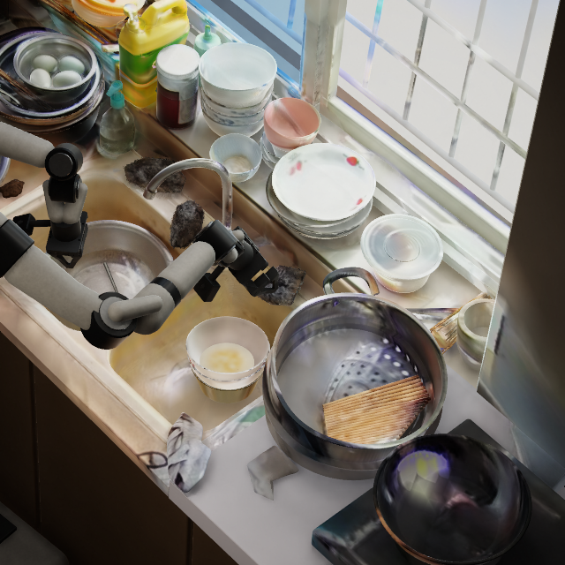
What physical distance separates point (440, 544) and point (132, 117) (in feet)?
3.948

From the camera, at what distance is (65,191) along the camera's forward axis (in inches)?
172.04

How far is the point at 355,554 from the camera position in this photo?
4.065 m

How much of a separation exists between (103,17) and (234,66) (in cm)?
31.3

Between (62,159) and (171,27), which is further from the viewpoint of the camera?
(171,27)

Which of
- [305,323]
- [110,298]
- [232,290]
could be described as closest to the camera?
[110,298]

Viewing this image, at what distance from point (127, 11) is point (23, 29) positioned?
1.176 feet

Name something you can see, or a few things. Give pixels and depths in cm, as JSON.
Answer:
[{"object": "bent flat scrap", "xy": [276, 466], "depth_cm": 423.2}, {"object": "black pot", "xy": [486, 509], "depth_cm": 410.7}, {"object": "white strawberry plate", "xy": [320, 188], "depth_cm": 455.3}, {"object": "white bowl", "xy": [231, 69], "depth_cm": 470.4}]

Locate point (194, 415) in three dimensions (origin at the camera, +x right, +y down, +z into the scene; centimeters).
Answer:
(-17.2, 26.0, 449.6)

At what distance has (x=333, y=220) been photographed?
14.615 feet

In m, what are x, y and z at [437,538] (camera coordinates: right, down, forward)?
(0.274, 0.453, 4.059)

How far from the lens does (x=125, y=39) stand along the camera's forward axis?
4632 mm

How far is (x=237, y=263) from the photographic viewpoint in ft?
14.225

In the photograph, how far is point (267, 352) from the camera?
14.613 ft

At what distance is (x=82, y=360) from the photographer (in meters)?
4.403

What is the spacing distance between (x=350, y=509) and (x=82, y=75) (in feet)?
3.957

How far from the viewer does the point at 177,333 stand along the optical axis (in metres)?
4.602

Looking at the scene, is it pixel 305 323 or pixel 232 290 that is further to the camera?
pixel 232 290
